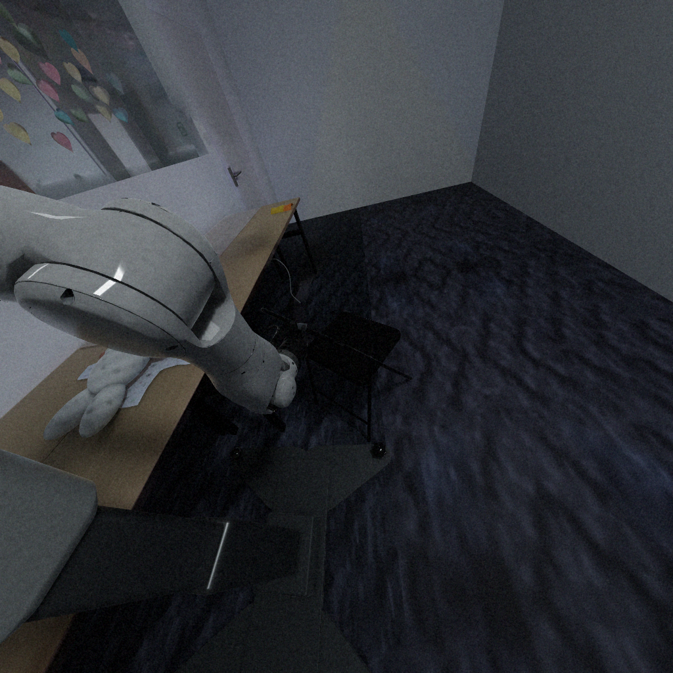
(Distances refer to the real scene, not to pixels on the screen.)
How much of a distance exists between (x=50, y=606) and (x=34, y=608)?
0.02m

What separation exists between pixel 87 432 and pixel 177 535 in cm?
46.3

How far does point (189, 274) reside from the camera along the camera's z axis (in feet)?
0.61

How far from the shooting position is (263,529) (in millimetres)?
622

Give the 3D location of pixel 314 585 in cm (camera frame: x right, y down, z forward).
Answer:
(-8.0, 91.2, 79.6)

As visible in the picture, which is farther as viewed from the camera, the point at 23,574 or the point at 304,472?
the point at 304,472

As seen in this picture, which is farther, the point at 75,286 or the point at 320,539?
the point at 320,539

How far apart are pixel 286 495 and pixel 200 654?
49.8 centimetres

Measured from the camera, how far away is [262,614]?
77.5 centimetres

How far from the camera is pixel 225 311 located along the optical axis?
24.8 centimetres

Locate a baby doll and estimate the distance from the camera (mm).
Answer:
(78,409), 659 mm

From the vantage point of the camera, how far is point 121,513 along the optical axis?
0.32 metres

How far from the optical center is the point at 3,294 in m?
0.16

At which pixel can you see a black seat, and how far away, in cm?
(367, 340), 104.2 cm

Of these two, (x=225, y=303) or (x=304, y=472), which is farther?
(x=304, y=472)

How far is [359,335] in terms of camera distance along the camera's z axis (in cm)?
107.3

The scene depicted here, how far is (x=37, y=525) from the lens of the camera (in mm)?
228

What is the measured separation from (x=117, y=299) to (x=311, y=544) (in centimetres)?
105.5

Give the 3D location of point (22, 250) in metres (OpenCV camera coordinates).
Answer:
(-0.204, -0.056, 0.141)
